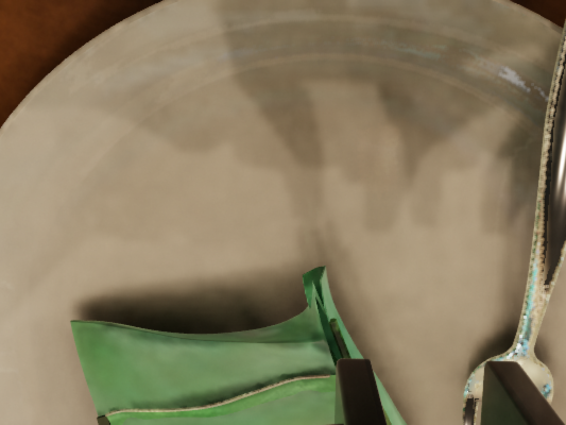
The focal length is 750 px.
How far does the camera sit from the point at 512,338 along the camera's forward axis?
0.789ft

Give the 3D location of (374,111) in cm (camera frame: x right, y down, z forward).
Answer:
(2.6, -2.8, 21.0)

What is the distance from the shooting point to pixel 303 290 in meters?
0.23

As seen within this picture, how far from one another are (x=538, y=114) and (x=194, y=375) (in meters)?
0.12

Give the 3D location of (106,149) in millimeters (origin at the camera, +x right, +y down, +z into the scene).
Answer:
(-50, -18, 212)

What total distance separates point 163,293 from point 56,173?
51mm

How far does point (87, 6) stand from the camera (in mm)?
206

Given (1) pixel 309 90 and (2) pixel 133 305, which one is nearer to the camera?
(1) pixel 309 90

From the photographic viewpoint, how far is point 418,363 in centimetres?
24.5

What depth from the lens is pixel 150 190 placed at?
22.1 centimetres

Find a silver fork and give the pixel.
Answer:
[564,126]

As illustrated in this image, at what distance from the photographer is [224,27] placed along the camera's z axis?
0.623ft

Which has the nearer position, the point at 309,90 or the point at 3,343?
the point at 309,90

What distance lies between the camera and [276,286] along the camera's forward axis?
0.768ft

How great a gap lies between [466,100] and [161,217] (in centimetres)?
9.4

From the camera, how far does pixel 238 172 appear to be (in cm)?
21.9

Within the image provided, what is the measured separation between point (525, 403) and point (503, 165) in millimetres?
90

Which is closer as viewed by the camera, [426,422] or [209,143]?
[209,143]
